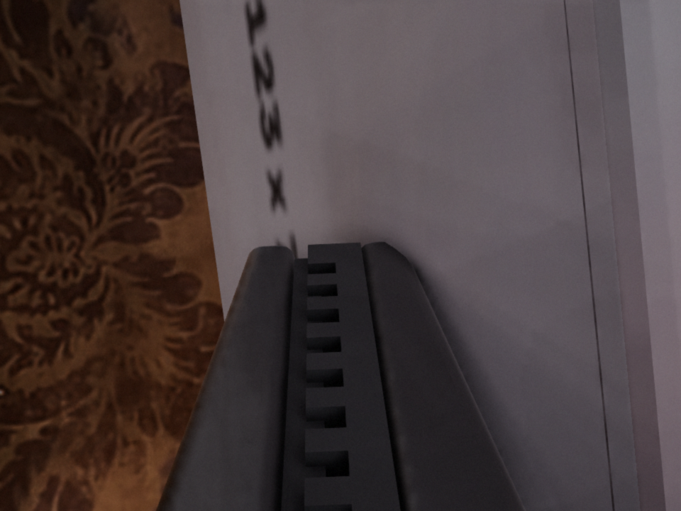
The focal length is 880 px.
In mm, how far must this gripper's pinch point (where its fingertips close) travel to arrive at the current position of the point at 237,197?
36

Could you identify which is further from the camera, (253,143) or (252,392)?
(253,143)

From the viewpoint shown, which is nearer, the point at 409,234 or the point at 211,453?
the point at 211,453

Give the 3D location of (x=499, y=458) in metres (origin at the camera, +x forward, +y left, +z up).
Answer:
(0.041, -0.007, -0.009)

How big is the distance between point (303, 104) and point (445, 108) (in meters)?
0.024

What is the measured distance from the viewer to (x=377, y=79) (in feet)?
0.210

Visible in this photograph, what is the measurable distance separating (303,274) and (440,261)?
10mm

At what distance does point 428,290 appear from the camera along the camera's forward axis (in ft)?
0.203

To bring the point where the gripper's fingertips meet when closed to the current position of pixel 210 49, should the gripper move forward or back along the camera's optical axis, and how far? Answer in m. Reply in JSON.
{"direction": "forward", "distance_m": 0.030}

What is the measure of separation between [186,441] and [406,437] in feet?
0.035

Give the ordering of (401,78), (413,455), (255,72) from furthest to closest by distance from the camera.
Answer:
(255,72), (401,78), (413,455)

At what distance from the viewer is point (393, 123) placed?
63mm

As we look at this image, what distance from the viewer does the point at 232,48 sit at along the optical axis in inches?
3.70

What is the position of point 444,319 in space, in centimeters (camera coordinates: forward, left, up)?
(6.1, -0.7, -0.4)

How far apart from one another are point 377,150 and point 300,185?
1.7 centimetres

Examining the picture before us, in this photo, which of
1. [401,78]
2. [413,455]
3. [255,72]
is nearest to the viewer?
[413,455]

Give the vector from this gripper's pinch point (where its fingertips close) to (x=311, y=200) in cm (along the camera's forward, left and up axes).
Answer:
(0.8, 0.2, 1.5)

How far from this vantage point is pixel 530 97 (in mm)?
48

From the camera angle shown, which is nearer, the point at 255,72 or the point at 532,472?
the point at 532,472

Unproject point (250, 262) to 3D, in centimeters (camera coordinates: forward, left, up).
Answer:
(6.4, 0.7, -0.1)

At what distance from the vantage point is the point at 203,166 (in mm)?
112

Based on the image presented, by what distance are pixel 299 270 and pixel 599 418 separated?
0.99 inches

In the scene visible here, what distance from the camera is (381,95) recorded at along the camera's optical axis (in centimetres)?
6.4

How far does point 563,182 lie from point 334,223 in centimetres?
3.2

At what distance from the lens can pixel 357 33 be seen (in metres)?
0.066

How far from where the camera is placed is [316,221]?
79mm
